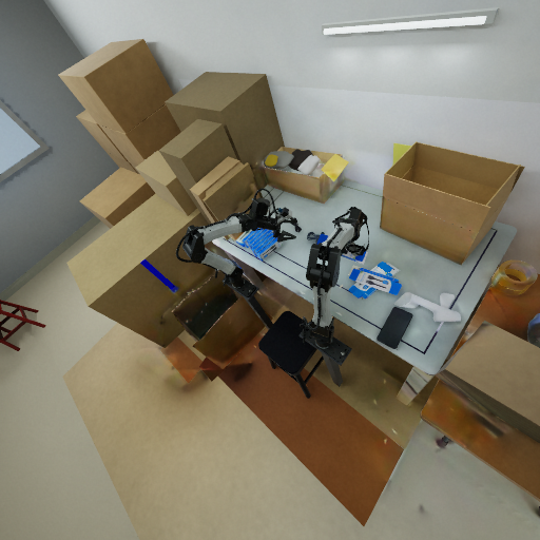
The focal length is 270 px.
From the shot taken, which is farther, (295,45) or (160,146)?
(160,146)

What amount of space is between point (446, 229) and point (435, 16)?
70.4 centimetres

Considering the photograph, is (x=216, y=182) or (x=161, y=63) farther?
(x=161, y=63)

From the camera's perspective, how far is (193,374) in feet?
6.654

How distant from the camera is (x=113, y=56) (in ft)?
5.903

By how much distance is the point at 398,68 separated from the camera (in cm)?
104.2

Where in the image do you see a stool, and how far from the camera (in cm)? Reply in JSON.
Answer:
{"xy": [289, 345], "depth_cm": 148.1}

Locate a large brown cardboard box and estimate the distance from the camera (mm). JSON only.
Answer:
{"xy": [455, 199], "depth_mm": 969}

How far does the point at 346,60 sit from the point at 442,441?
1.887 m

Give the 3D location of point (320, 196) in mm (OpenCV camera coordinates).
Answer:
(288, -421, 1552)

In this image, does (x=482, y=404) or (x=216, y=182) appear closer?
(x=482, y=404)

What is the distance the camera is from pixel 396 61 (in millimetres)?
1031

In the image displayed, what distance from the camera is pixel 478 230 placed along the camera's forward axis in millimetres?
984

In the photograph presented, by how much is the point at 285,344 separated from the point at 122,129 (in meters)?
1.915

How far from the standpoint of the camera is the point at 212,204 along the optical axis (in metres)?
1.372

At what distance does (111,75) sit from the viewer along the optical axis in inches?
70.84

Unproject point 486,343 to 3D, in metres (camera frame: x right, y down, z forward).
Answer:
(0.683, 0.231, 0.851)

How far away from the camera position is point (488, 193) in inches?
43.75

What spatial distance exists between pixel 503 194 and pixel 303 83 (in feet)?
3.373
